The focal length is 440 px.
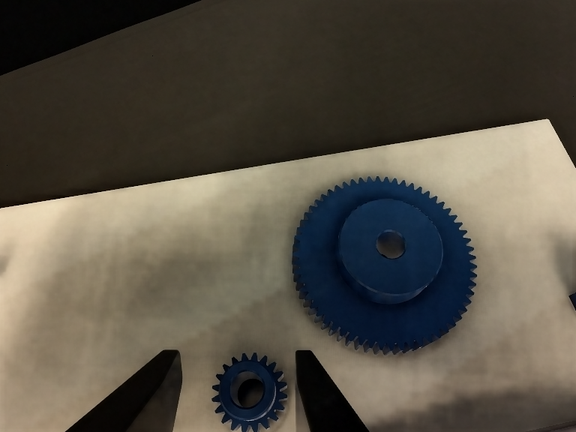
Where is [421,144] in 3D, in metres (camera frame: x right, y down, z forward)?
(0.055, -0.029, 0.179)

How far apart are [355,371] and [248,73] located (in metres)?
0.138

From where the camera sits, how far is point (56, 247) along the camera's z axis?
0.160 metres

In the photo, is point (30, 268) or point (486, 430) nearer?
point (486, 430)

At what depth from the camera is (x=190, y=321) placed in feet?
0.487

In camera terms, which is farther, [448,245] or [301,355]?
[448,245]

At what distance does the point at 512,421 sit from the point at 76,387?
138 millimetres

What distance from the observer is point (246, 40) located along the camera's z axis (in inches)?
8.37

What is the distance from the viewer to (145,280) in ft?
0.506

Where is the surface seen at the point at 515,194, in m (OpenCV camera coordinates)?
(0.088, -0.008, 0.170)

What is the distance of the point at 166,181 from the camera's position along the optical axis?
0.562 feet

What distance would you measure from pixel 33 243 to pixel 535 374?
18.0cm

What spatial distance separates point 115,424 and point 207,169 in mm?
116

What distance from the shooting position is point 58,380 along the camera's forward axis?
0.140m

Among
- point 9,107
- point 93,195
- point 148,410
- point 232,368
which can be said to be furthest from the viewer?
point 9,107

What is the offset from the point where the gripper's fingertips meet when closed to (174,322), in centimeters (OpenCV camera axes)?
(-2.6, -0.3, 3.5)

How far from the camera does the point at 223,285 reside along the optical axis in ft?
0.504

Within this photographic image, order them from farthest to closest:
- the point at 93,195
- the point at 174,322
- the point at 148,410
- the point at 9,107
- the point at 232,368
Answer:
the point at 9,107 > the point at 93,195 > the point at 174,322 > the point at 232,368 > the point at 148,410

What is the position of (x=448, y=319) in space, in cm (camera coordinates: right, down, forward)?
(5.1, 3.3, 13.9)

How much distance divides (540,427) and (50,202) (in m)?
0.186

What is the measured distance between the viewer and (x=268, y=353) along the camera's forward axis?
0.144 meters

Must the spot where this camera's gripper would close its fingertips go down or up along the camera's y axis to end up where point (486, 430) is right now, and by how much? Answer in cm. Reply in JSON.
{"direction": "down", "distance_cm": 2.7}

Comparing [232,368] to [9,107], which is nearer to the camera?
[232,368]

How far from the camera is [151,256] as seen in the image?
158mm

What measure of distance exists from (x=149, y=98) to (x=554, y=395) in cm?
19.3

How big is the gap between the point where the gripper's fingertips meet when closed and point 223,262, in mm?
50

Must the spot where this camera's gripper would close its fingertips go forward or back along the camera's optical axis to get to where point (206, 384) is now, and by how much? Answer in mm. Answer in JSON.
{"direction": "forward", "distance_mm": 26}
